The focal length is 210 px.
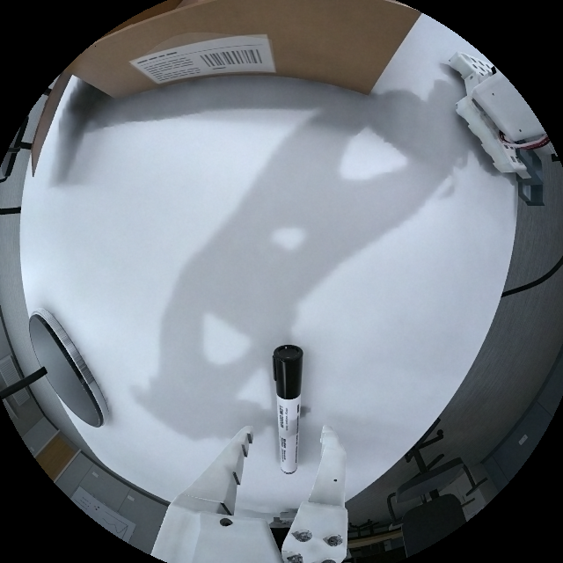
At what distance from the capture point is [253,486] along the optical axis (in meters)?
0.173

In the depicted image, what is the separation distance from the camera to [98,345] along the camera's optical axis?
0.135 metres

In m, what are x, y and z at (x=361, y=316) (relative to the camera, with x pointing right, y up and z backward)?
(0.045, -0.020, -0.111)

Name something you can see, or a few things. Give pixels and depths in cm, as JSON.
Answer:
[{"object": "white pen", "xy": [289, 449], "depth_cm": 12.3}]

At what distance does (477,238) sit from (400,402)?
0.132 metres

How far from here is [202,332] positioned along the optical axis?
120mm

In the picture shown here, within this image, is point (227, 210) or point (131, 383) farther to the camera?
point (131, 383)

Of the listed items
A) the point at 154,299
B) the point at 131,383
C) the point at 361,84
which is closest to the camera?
the point at 361,84

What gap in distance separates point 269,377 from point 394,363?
0.273 feet

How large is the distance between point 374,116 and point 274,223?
86 mm

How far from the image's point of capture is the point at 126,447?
0.613ft

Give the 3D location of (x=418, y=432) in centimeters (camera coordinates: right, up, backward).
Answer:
(13.4, -14.7, -13.5)

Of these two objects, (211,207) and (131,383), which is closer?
(211,207)

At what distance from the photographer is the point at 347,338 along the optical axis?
0.115 m

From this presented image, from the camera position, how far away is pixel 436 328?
0.361 feet

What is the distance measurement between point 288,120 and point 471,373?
174.6 centimetres

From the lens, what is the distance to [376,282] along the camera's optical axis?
106 millimetres

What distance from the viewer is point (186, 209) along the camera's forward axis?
4.07 inches
